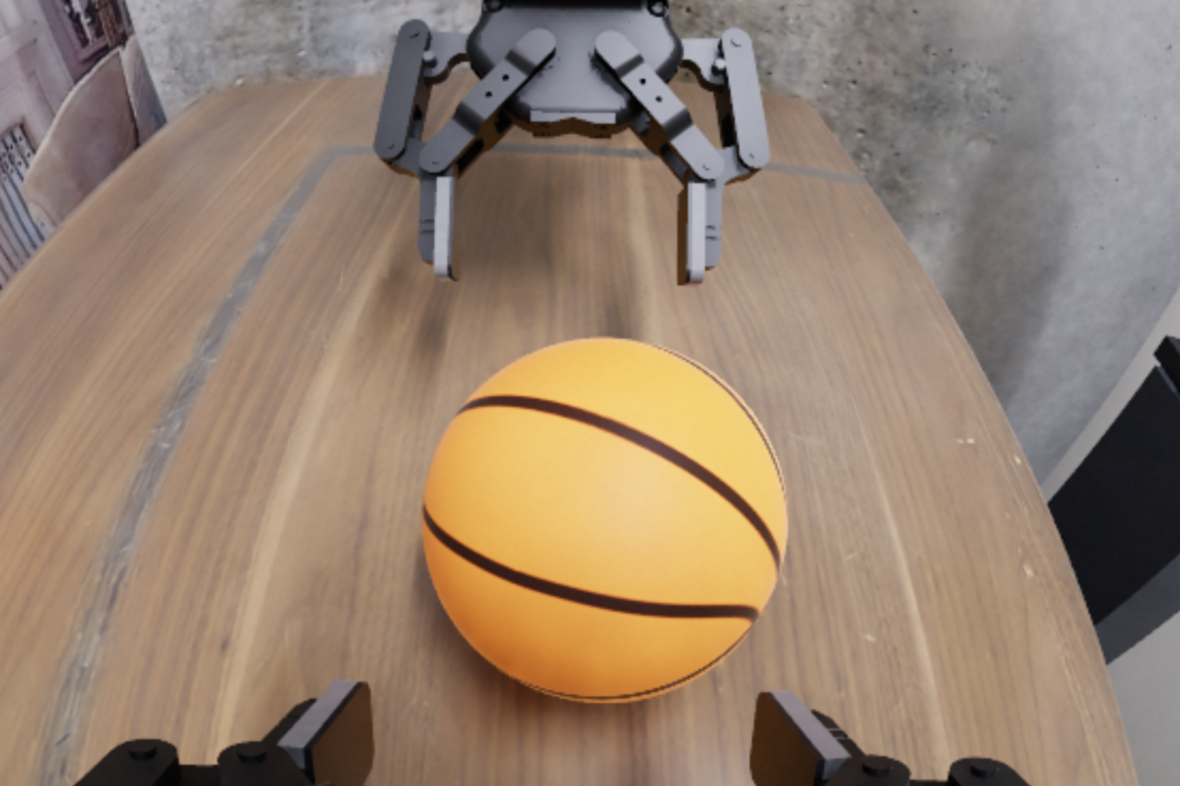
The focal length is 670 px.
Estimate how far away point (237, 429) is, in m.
0.31
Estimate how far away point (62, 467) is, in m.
0.28
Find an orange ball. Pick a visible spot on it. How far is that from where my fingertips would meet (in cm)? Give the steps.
Where the fingertips would meet: pixel (563, 722), depth ≈ 14.3 cm
Orange ball: pixel (616, 580), depth ≈ 15.8 cm
Forward = object depth − fingertip depth = 15.8 − 14.3 = 1.5 cm
Right of the fingertips ≈ 1.3 cm
Down from the fingertips ≈ -3.0 cm
Total distance = √(forward² + right² + down²) = √(1.5² + 1.3² + (-3.0)²) = 3.6 cm
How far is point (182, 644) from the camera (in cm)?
23.3
